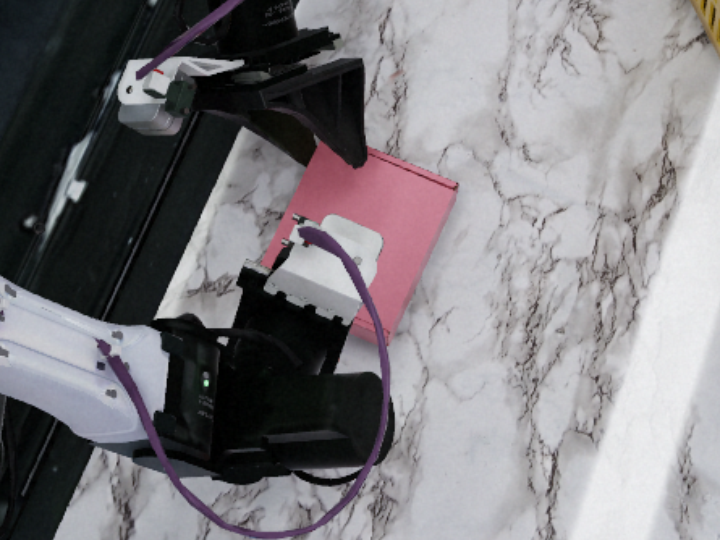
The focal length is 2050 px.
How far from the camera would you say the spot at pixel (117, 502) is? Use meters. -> 1.43
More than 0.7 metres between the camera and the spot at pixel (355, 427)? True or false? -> True.
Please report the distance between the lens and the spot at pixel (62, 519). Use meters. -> 1.43
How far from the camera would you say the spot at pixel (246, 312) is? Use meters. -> 1.34
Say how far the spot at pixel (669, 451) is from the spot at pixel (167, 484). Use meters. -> 0.35
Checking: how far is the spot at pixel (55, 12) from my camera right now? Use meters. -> 1.55
